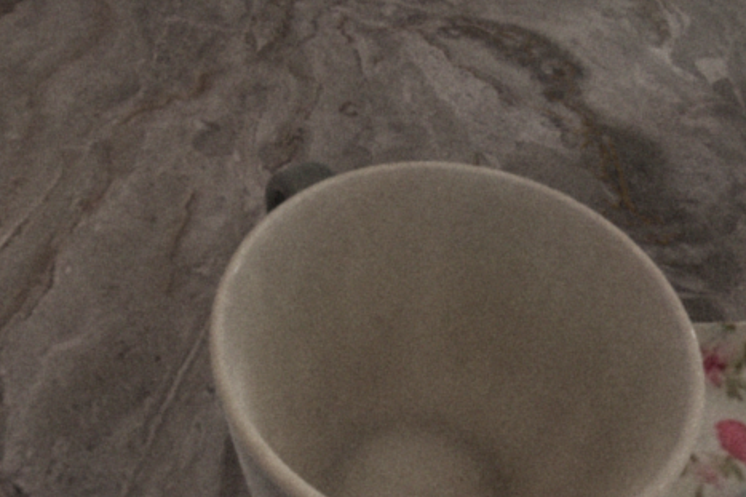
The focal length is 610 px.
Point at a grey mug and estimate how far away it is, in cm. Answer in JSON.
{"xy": [524, 417], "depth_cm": 15.9}
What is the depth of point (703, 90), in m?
0.36
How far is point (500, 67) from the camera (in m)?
0.38
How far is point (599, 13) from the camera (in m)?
0.44
